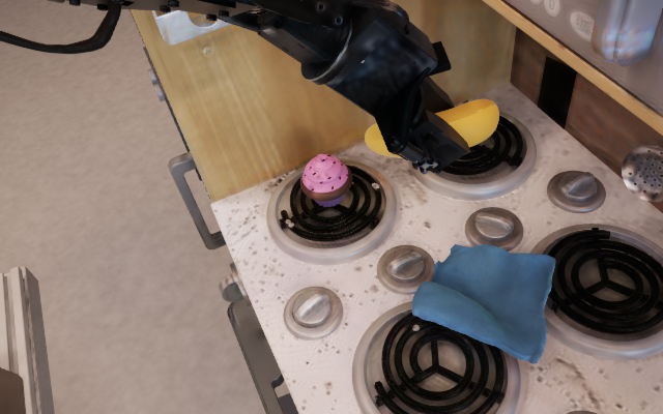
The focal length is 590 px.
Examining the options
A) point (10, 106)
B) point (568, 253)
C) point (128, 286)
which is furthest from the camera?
point (10, 106)

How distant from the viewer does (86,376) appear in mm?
1212

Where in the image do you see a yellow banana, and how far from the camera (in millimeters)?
(473, 126), 359 millimeters

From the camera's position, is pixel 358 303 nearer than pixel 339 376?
No

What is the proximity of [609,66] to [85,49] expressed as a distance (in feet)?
0.889

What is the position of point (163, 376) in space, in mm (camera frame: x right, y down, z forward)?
(-338, 340, 1190)

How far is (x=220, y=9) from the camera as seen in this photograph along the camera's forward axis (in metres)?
0.271

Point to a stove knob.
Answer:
(489,231)

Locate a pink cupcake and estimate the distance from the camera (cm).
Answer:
[322,171], 55.9 cm

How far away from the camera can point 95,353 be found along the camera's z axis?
1245 millimetres

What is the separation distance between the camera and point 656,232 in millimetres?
545

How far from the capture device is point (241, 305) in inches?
27.88

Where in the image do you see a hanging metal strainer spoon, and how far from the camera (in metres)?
[636, 158], 0.537 metres

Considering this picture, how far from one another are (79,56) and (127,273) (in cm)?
101.8

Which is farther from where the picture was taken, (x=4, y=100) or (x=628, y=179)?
(x=4, y=100)

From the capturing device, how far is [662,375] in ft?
1.506

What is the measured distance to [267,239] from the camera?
1.968 ft

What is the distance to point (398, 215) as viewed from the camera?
598 mm

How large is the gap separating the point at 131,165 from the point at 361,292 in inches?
48.83

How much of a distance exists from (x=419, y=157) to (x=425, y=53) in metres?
0.055

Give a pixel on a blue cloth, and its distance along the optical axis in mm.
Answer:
(463,289), 525 mm

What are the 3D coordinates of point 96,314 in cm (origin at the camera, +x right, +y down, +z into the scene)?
(-51.9, 23.7, 131.1)
